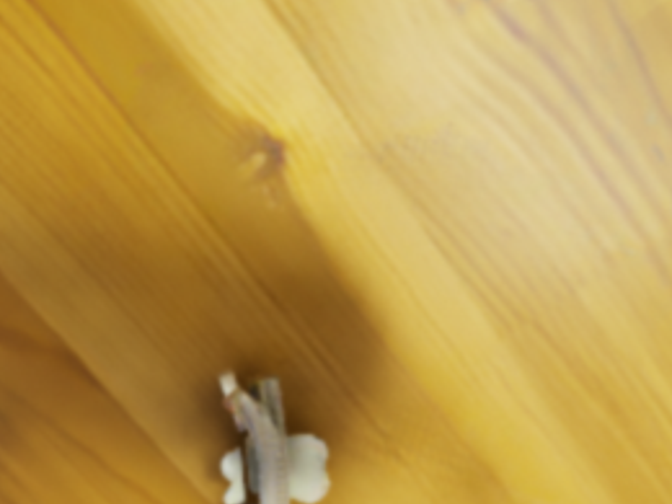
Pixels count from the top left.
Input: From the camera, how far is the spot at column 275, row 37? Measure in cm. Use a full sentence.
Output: The estimated depth of the spot at column 275, row 37 from the camera is 11.6 centimeters.
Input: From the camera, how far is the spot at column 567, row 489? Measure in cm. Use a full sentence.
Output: The estimated depth of the spot at column 567, row 489 from the camera is 15.8 centimeters.
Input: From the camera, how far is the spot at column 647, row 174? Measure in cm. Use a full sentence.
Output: The estimated depth of the spot at column 647, row 174 from the camera is 13.8 centimeters.
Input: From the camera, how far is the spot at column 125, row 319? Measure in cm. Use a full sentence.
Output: The estimated depth of the spot at column 125, row 319 from the camera is 12.7 centimeters.
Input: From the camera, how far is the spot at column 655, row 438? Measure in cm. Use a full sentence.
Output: The estimated depth of the spot at column 655, row 438 from the camera is 15.8 centimeters.
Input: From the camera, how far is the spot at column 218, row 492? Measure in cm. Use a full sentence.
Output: The estimated depth of the spot at column 218, row 492 from the camera is 14.3 centimeters.
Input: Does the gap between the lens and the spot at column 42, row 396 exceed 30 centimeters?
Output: Nope
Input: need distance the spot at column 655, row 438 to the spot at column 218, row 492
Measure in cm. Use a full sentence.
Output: The actual distance between the spot at column 655, row 438 and the spot at column 218, row 492 is close to 10.4 centimeters.
